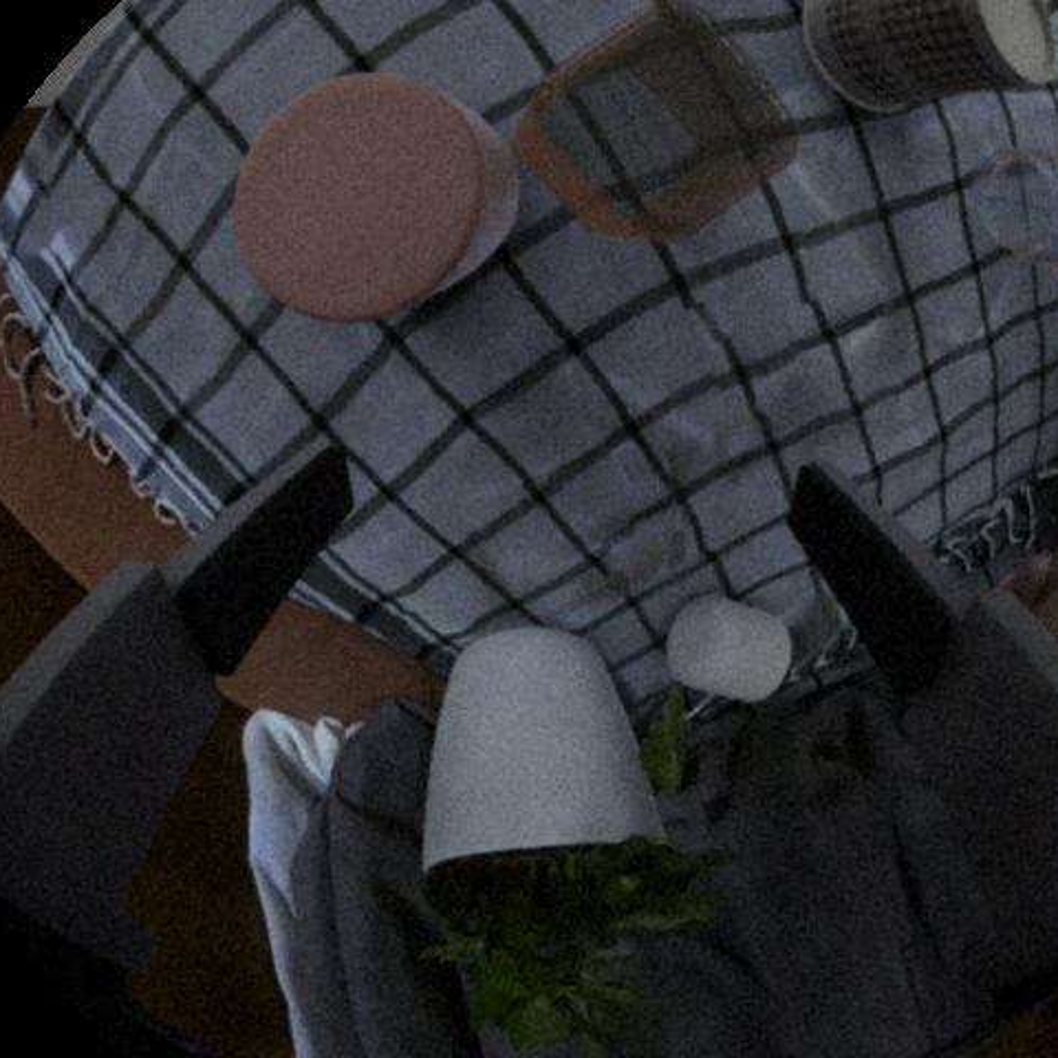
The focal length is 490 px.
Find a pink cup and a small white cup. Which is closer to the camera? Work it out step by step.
Pink cup: at (441, 197), depth ≈ 8.1 cm
Small white cup: at (757, 666), depth ≈ 29.2 cm
Comparison: 8.1 < 29.2
Closer to the camera: pink cup
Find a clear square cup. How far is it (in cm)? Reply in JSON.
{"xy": [640, 148], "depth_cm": 9.0}
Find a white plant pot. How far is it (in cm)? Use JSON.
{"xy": [554, 748], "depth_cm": 23.8}
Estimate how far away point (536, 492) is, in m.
0.26
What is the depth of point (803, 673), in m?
0.37
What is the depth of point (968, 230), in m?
0.18
